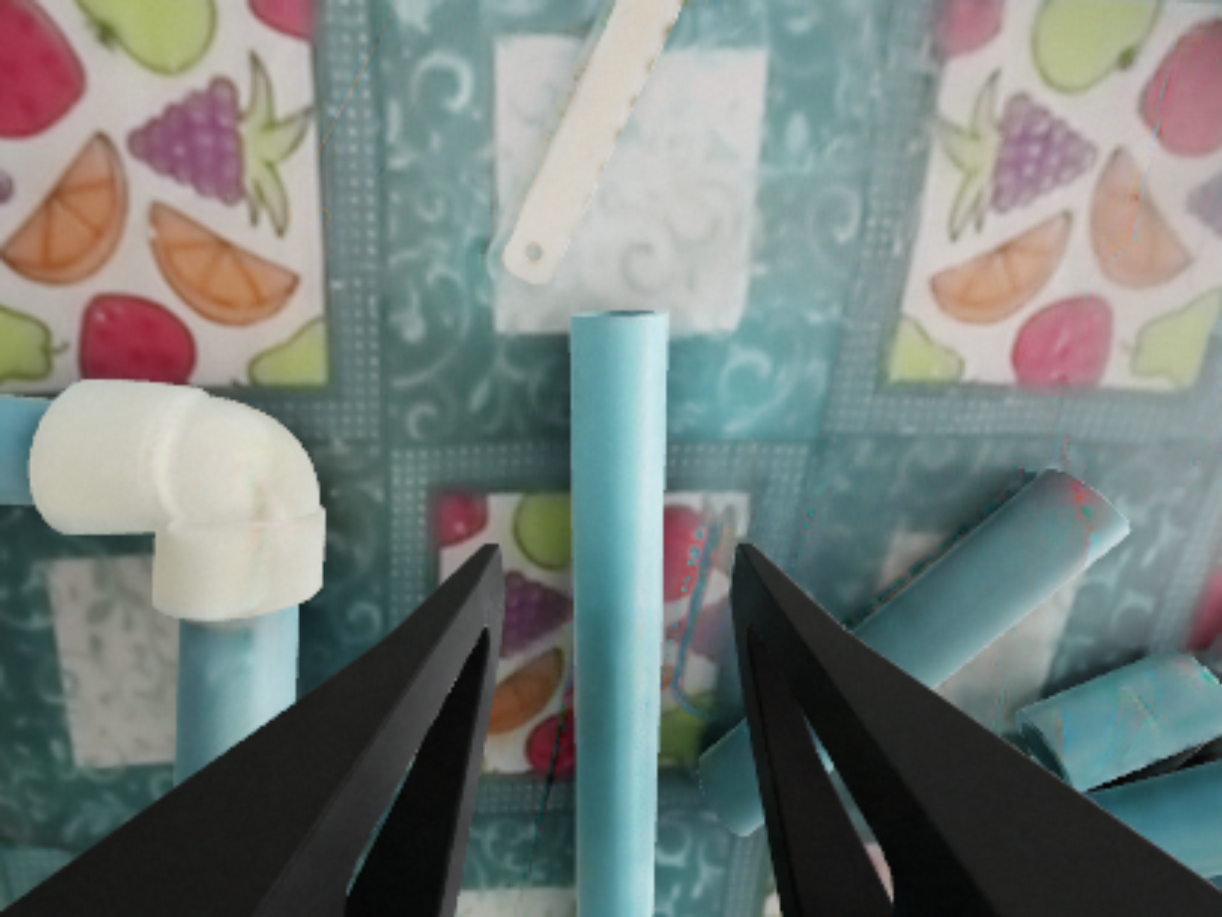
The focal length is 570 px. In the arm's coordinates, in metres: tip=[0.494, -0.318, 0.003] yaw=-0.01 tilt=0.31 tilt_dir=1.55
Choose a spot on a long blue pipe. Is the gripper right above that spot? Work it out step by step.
Long blue pipe: at (634, 446)
Going straight down, the gripper lands at: (618, 541)
Gap right in the picture ≈ 0.003 m
Gap up in the picture ≈ 0.021 m
Picture right, in the arm's axes = (cos(yaw), sin(yaw)) = (cos(-0.01), sin(-0.01)) = (1.000, -0.010)
Picture up, in the arm's axes = (-sin(yaw), cos(yaw)) = (0.010, 1.000)
Move = gap right × picture right + gap up × picture up = 0.003 × (1.000, -0.010) + 0.021 × (0.010, 1.000) = (0.003, 0.021) m
Target = tip + move = (0.494, -0.318) + (0.003, 0.021) = (0.497, -0.297) m
Distance to move = √(0.003² + 0.021²) = 0.021 m
Lined up (within 0.02 m)? 0.021 ≥ 0.02, so no
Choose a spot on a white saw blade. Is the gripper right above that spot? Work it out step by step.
White saw blade: at (625, 58)
Going straight down, the gripper lands at: (618, 541)
Gap right in the picture ≈ 0.000 m
Gap up in the picture ≈ 0.099 m
Picture right, in the arm's axes = (cos(yaw), sin(yaw)) = (cos(-0.01), sin(-0.01)) = (1.000, -0.010)
Picture up, in the arm's axes = (-sin(yaw), cos(yaw)) = (0.010, 1.000)
Move = gap right × picture right + gap up × picture up = 0.000 × (1.000, -0.010) + 0.099 × (0.010, 1.000) = (0.001, 0.099) m
Target = tip + move = (0.494, -0.318) + (0.001, 0.099) = (0.495, -0.219) m
Distance to move = √(0.001² + 0.099²) = 0.099 m
Lined up (within 0.02 m)? 0.099 ≥ 0.02, so no
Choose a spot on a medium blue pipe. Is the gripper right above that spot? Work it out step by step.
Medium blue pipe: at (1038, 536)
Going straight down, the gripper lands at: (618, 541)
Gap right in the picture ≈ 0.096 m
Gap up in the picture ≈ 0.000 m
Picture right, in the arm's axes = (cos(yaw), sin(yaw)) = (cos(-0.01), sin(-0.01)) = (1.000, -0.010)
Picture up, in the arm's axes = (-sin(yaw), cos(yaw)) = (0.010, 1.000)
Move = gap right × picture right + gap up × picture up = 0.096 × (1.000, -0.010) + 0.000 × (0.010, 1.000) = (0.096, -0.001) m
Target = tip + move = (0.494, -0.318) + (0.096, -0.001) = (0.590, -0.319) m
Distance to move = √(0.096² + (-0.001)²) = 0.096 m
Lined up (within 0.02 m)? 0.096 ≥ 0.02, so no
